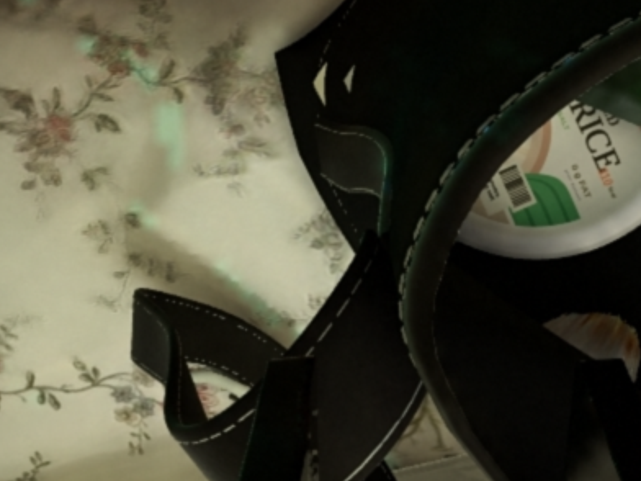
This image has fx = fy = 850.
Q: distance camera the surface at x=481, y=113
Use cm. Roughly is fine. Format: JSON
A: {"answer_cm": 15}
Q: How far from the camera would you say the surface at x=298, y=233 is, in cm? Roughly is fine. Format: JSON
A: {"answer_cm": 47}
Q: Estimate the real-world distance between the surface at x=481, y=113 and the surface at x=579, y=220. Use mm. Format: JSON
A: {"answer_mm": 215}
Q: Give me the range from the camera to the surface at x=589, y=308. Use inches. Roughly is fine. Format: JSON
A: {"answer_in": 16}
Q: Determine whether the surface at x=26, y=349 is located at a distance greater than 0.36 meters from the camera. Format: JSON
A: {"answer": true}
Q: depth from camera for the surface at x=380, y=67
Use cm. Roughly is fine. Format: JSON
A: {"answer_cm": 33}
